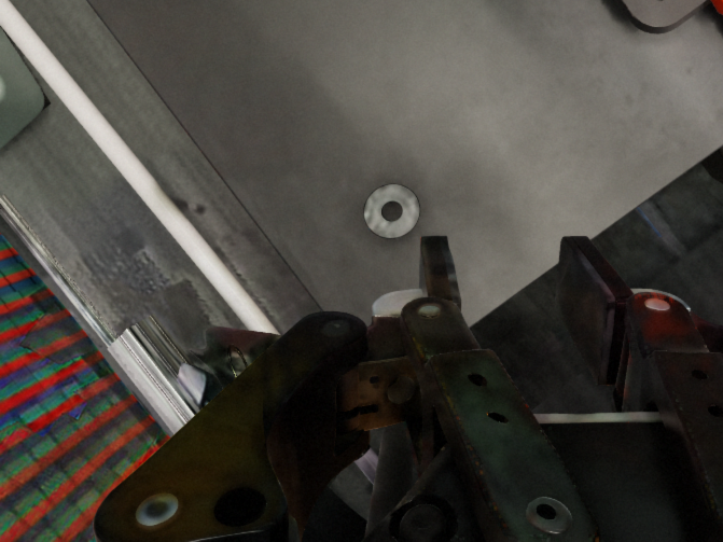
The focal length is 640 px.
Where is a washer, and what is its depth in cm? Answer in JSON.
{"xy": [387, 192], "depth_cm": 23.1}
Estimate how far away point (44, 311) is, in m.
0.904
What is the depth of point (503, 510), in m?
0.075
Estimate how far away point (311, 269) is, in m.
0.236
